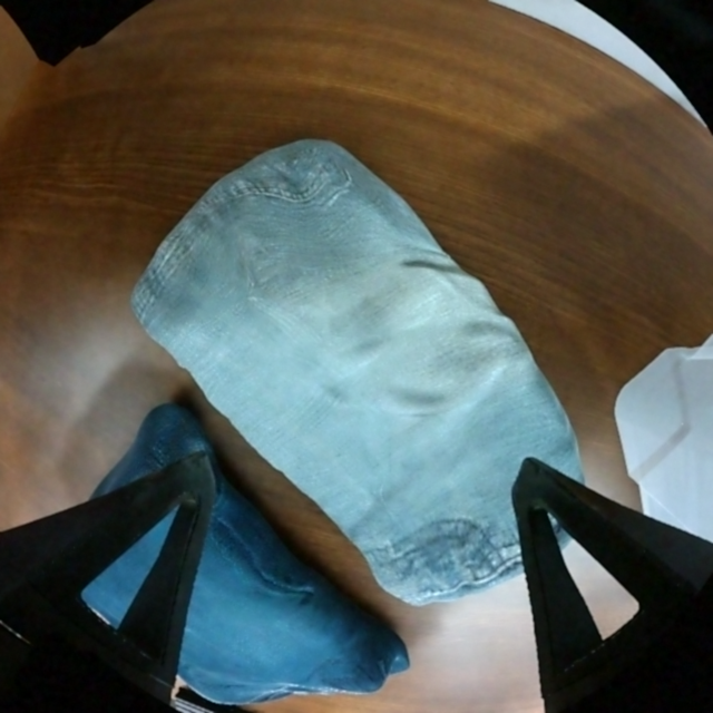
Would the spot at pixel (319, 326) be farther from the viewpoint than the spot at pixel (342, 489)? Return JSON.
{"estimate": false}

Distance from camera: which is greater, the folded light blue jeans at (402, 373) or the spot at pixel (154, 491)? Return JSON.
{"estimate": "folded light blue jeans at (402, 373)"}

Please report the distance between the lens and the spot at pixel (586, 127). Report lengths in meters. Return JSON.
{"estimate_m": 0.170}

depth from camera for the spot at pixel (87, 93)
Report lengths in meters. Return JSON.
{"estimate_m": 0.178}

